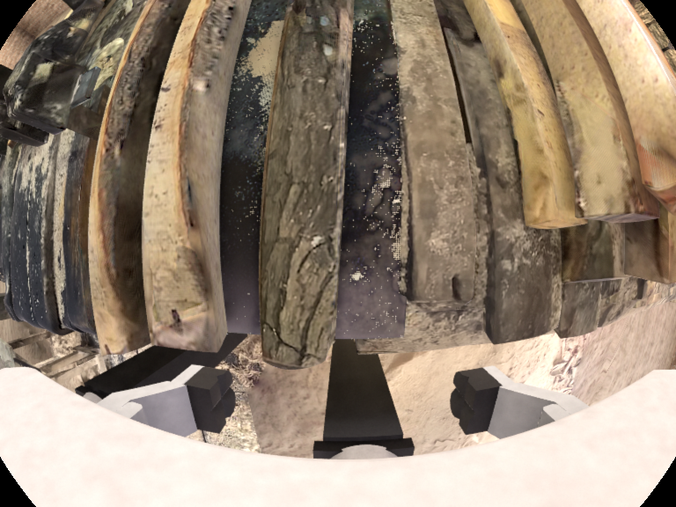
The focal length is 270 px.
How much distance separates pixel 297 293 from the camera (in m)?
0.35

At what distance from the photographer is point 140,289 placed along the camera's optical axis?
13.46 inches

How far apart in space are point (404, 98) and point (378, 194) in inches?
6.56

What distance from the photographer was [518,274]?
35.6cm

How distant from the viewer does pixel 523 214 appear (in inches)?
14.46

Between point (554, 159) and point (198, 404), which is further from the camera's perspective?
point (554, 159)

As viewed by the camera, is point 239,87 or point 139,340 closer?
point 139,340

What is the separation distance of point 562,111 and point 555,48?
13.7 cm

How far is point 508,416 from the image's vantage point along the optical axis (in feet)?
0.20

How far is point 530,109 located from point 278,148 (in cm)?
39.8

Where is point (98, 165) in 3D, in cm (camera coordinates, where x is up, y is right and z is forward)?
(13.0, -35.5, 27.7)

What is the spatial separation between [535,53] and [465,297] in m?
0.50

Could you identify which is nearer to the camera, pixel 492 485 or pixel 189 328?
pixel 492 485

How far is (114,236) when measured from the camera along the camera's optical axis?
30.1 centimetres

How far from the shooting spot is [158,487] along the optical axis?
2.2 centimetres

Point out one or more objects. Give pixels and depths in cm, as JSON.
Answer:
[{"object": "weathered wooden boards", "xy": [423, 228], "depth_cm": 36.9}, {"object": "pale wooden plank", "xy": [198, 312], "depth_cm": 27.3}, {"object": "bark covered wooden slab", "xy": [303, 53], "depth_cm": 33.1}, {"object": "tan timber", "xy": [585, 91], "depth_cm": 22.4}]

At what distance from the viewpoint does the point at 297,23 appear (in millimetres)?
335

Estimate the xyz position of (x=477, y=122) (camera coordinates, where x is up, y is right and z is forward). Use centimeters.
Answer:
(23.0, 24.6, 39.8)
